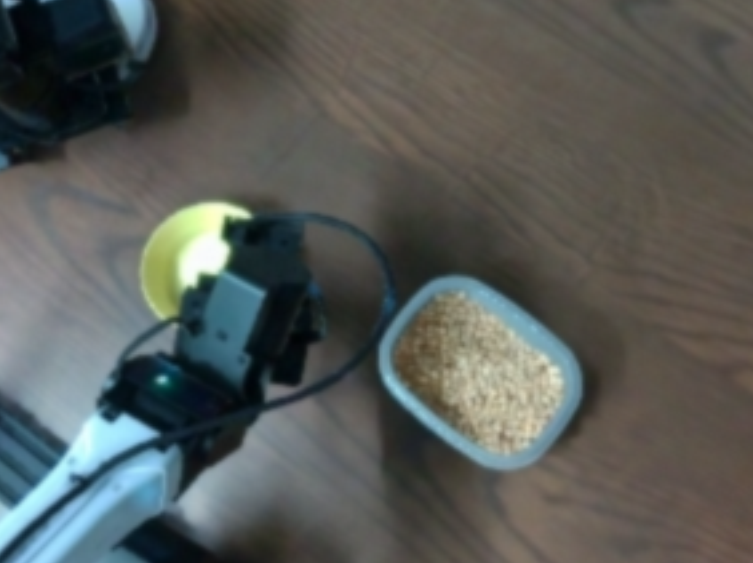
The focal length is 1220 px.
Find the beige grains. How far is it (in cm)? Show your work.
Pixel: (503, 334)
Edge pixels: (480, 321), (532, 365)
Apparent size = sqrt((532 - 480)^2 + (365 - 321)^2) = 68 px
True size ≈ 5.8 cm
Distance = focal length * true size / apparent size = 1220 * 5.8 / 68 = 104.1 cm
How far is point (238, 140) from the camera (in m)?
1.178
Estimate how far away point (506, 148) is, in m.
1.160
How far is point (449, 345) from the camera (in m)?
1.038
